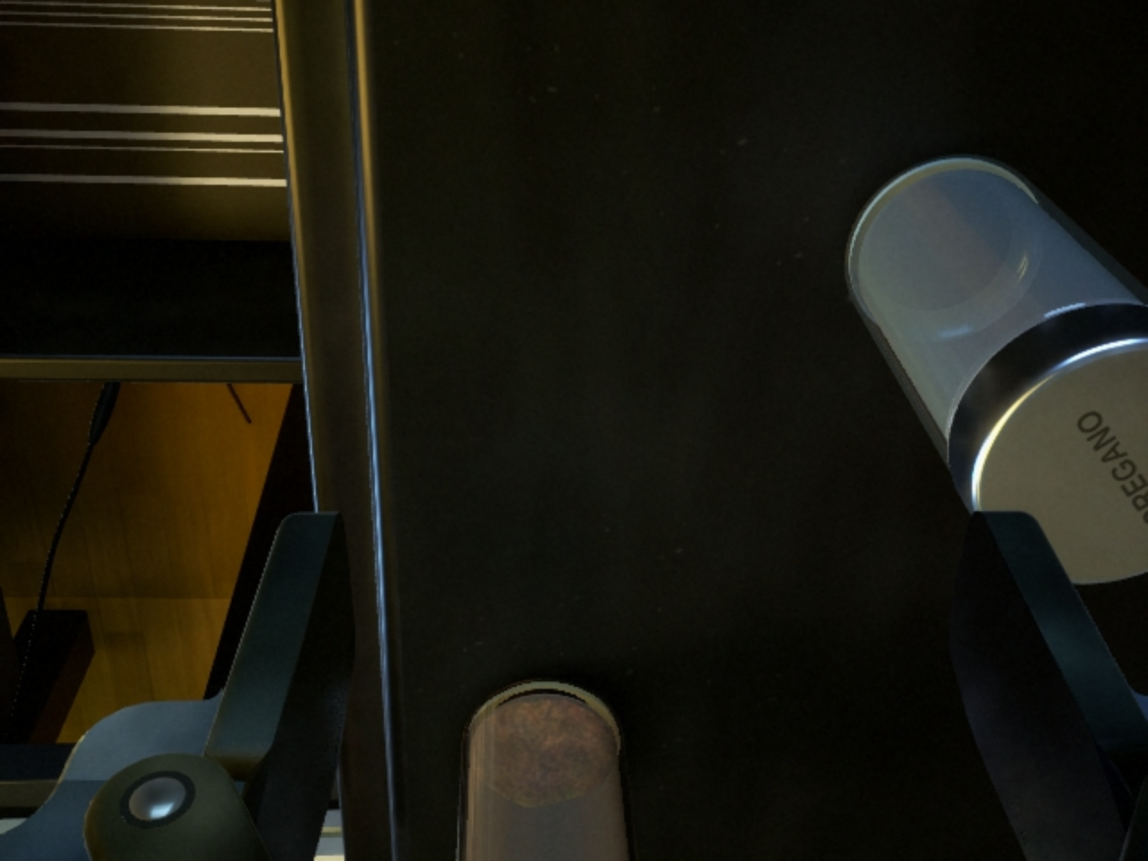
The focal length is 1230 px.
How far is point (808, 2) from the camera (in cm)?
23.9
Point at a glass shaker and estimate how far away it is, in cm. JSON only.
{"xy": [921, 298], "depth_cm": 21.8}
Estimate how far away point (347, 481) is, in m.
0.29
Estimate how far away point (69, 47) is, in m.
0.63
